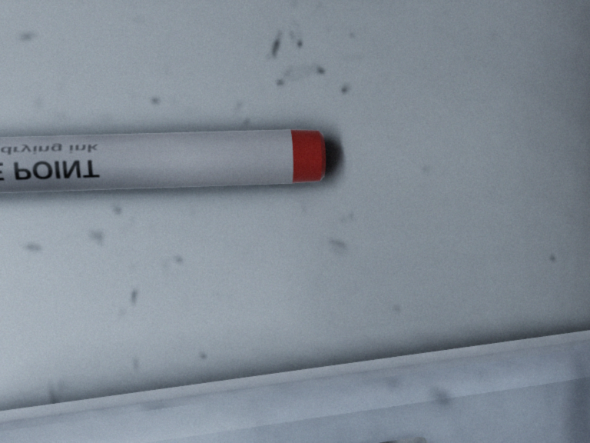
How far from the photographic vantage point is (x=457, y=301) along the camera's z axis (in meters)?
0.15

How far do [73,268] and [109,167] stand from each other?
0.02m

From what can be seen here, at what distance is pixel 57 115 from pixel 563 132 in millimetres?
94

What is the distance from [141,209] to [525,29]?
0.08 metres

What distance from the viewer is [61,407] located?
5.13 inches

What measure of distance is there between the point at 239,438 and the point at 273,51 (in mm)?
72

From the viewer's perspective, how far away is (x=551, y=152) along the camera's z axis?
15.6cm

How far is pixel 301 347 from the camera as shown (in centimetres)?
14.8

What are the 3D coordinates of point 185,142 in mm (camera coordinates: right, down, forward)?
(-19, -14, 142)

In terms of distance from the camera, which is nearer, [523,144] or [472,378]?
[472,378]

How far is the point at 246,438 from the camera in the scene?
123 mm

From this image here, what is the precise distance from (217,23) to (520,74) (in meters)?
0.06

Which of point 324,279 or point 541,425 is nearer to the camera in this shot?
point 541,425

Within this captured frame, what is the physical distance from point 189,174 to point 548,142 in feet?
0.22

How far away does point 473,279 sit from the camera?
0.15 m

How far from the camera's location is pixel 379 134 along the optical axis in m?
0.15

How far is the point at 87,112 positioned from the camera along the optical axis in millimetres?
151

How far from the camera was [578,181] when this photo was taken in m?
0.15

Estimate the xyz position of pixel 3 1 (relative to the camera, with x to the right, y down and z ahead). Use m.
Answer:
(-0.054, -0.041, 0.153)

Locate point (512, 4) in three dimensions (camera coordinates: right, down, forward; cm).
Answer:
(4.2, -4.2, 15.9)
